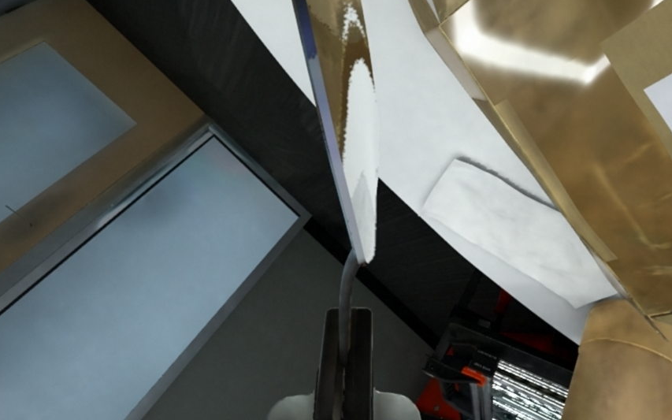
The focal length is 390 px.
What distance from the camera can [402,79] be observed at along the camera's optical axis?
1.144ft

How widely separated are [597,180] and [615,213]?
26mm

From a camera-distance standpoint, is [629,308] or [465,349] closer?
[629,308]

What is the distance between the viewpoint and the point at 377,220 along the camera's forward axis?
2055mm

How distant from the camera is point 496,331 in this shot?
2.183 ft

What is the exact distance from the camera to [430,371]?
65.4cm

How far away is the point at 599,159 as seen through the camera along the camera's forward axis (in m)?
0.211

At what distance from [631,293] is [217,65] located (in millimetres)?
1962

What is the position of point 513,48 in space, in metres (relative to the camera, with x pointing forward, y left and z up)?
(0.198, -0.094, 0.085)

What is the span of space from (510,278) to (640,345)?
0.146 metres

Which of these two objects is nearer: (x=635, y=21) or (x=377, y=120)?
(x=377, y=120)

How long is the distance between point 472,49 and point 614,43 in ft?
0.217

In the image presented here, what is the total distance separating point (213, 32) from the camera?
1744 millimetres

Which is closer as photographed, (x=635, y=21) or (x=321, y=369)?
(x=321, y=369)

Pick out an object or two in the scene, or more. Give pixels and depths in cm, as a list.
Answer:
- white napkin [489, 207]: 39.2 cm
- metal utensil [344, 109]: 4.5 cm
- brown cardboard box [671, 153]: 19.5 cm

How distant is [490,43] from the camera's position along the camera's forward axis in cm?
20.2

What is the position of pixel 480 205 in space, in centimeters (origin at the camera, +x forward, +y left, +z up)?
(39.8, -15.4, 0.5)

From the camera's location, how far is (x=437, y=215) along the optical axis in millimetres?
440
